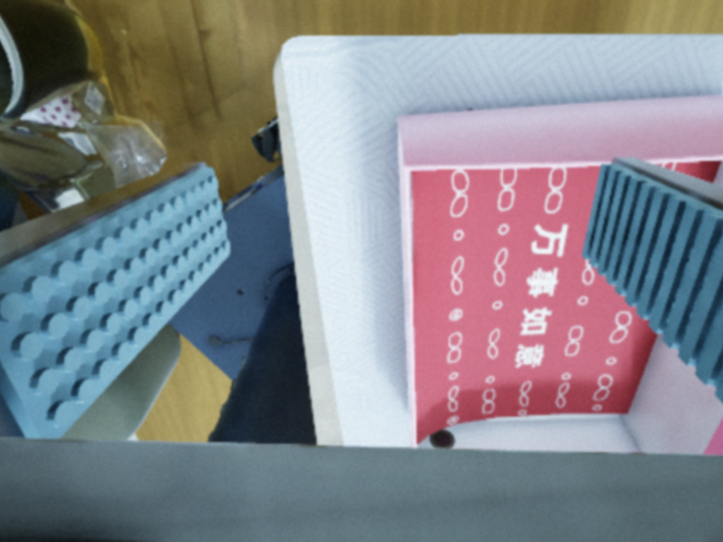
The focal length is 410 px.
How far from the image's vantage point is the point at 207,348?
36.50 inches

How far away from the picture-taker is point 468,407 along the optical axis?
360 mm

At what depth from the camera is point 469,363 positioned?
1.092 feet

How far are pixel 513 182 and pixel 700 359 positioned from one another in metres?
0.215

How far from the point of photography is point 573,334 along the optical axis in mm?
318

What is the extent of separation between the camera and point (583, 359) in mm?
330

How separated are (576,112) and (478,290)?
0.425 feet

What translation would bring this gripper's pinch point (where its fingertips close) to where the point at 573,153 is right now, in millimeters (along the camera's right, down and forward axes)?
(78, -29, 60)

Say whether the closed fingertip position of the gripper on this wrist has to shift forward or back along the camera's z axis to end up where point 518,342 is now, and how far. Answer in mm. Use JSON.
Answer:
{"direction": "forward", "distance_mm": 217}

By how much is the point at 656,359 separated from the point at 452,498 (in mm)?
377

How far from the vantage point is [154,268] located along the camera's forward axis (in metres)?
0.074

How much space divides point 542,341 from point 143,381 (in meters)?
1.028

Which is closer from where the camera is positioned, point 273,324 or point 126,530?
point 126,530

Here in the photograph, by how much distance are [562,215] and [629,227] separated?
209mm

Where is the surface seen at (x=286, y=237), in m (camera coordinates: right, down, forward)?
(-0.137, -0.062, 0.774)

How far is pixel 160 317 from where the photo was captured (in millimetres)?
75

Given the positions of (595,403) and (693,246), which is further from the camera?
(595,403)

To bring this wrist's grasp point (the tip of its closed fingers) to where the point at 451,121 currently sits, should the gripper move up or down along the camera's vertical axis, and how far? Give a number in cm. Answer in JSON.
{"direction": "up", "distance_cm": 6.6}

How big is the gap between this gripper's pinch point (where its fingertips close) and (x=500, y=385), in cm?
29.1

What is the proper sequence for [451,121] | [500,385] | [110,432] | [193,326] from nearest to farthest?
[451,121], [500,385], [193,326], [110,432]

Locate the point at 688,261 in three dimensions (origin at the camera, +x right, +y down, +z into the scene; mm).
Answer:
(51, -1, 61)

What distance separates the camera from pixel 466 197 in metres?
0.259

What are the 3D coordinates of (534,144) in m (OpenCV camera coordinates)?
(0.078, -0.057, 0.182)

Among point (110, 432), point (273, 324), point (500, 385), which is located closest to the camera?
point (500, 385)

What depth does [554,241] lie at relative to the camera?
27.7 centimetres

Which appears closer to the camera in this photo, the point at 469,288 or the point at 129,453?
the point at 129,453

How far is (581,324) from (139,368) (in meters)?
1.053
